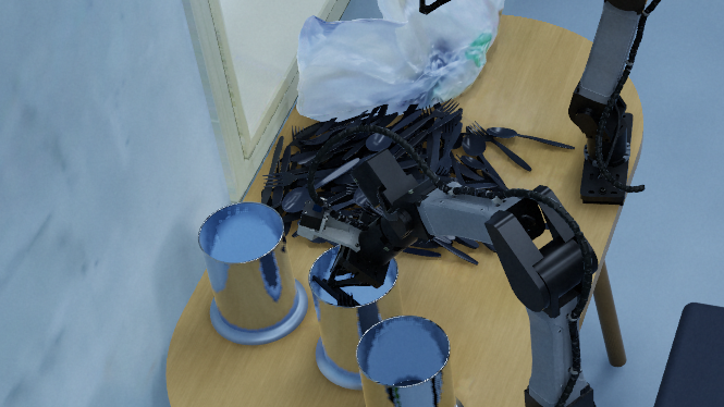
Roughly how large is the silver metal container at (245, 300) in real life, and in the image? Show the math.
True size ~ 21.8 cm
Opposite edges: (225, 205), (270, 342)
Size in the image = sqrt((270 - 225)**2 + (342 - 205)**2) = 144 px
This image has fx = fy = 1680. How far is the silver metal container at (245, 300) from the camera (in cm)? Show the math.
Distance = focal length * true size / size in the image = 1680 * 21.8 / 144 = 254.3 cm
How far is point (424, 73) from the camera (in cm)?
277.8
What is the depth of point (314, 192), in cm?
226.9
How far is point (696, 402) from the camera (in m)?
2.71
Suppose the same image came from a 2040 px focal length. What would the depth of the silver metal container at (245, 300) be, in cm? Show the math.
Distance = focal length * true size / size in the image = 2040 * 21.8 / 144 = 308.8 cm
